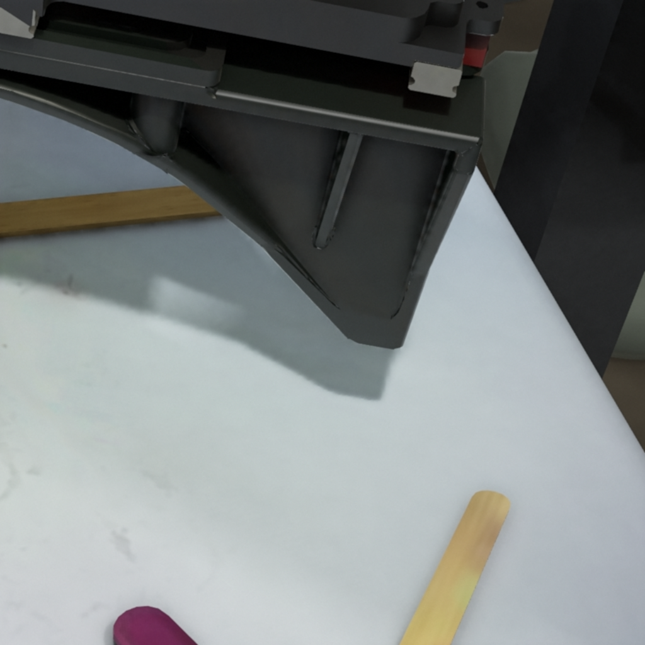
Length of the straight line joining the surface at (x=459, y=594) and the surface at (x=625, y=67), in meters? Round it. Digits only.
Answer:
0.36
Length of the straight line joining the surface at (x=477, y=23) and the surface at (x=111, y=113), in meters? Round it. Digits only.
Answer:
0.07
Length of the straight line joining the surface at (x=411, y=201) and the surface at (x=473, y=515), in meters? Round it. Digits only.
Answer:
0.09
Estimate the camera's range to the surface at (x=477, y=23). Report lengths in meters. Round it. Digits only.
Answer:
0.38
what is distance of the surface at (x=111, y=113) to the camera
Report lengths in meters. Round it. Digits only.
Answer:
0.39
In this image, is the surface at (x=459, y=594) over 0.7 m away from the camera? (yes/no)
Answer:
No.
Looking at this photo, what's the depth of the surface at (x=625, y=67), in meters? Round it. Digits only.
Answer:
0.76
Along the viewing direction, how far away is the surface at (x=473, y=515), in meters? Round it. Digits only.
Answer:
0.47
